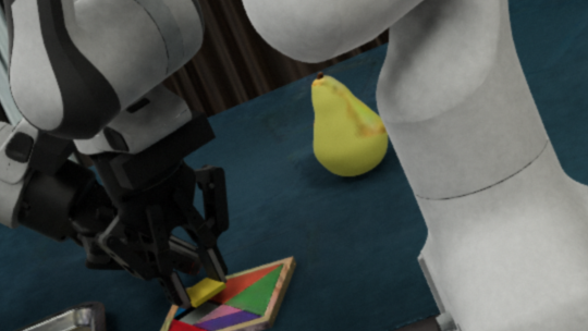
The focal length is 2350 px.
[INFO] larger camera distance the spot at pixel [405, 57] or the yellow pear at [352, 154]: yellow pear at [352, 154]
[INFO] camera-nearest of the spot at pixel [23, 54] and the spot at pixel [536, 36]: spot at pixel [23, 54]
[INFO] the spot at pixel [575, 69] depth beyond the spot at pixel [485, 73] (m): 0.61
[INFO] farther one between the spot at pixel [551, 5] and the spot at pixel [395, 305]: spot at pixel [551, 5]
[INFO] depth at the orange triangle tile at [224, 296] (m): 2.14
